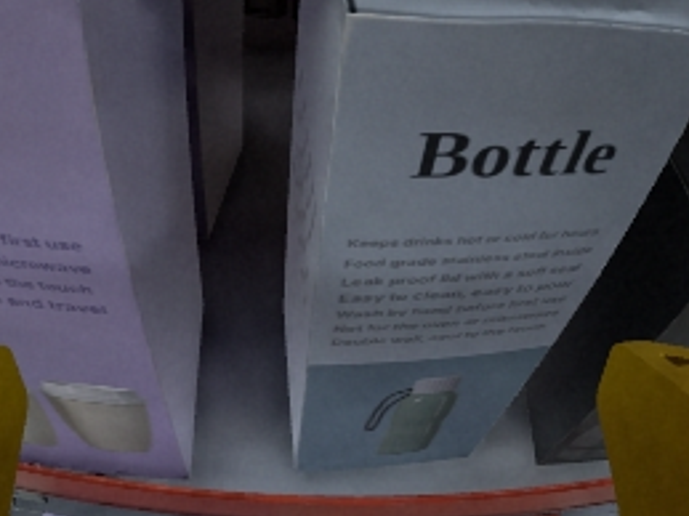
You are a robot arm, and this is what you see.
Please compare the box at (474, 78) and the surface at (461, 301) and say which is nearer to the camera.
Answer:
box at (474, 78)
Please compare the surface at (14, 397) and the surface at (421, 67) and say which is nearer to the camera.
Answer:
surface at (14, 397)
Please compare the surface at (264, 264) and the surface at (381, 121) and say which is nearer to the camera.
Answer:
surface at (381, 121)
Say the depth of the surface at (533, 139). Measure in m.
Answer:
0.134
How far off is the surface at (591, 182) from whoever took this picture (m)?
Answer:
0.148
